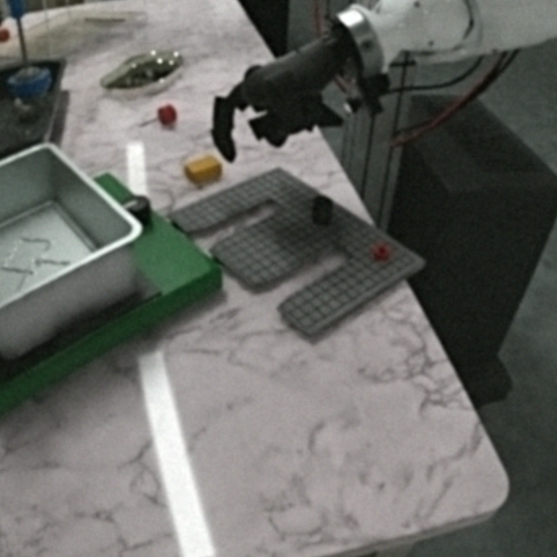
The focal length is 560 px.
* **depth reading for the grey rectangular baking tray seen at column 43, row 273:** 0.512m.
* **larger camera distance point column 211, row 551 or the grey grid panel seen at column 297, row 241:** The grey grid panel seen at column 297, row 241.
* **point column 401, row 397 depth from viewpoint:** 0.458m.
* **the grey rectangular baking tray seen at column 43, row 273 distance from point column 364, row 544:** 0.382m.
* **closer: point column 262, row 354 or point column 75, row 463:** Point column 75, row 463.
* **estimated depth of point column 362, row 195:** 1.049m.
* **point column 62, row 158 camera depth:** 0.547m.
